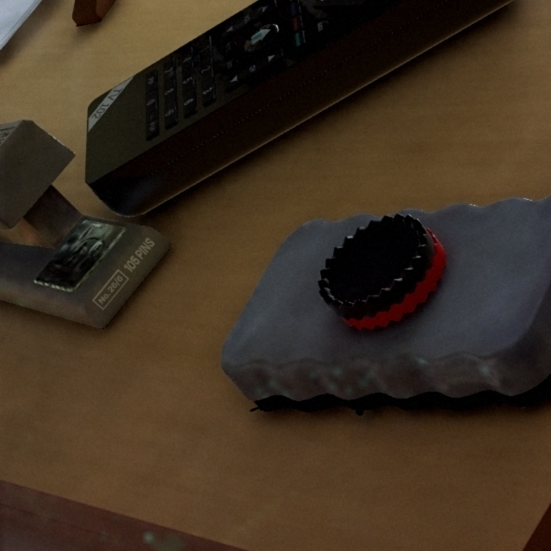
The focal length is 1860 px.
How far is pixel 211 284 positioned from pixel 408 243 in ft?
0.365

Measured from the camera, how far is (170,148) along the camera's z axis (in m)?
0.604

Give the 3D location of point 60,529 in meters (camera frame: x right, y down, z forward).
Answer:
(-0.066, 0.078, 0.573)

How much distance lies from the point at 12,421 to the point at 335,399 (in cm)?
13.7

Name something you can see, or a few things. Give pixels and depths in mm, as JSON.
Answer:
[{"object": "black disc", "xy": [380, 279], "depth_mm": 476}, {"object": "remote control", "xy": [282, 71], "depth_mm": 590}, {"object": "silver stapler", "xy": [63, 243], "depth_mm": 625}, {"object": "red disc", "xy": [420, 295], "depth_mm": 473}]

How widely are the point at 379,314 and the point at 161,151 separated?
154 mm

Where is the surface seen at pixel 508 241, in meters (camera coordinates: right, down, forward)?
(0.059, -0.009, 0.473)

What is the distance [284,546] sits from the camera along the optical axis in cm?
47.2

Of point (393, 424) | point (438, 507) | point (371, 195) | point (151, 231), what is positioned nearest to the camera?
point (438, 507)

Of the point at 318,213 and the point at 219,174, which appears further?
the point at 219,174

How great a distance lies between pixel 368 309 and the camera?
18.57 inches

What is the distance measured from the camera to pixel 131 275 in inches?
23.53

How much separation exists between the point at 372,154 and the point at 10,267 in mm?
138

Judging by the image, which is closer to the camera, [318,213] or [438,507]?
[438,507]

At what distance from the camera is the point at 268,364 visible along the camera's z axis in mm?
495

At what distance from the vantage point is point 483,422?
46.2 cm

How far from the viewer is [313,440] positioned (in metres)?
0.495

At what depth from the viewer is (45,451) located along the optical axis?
564 millimetres
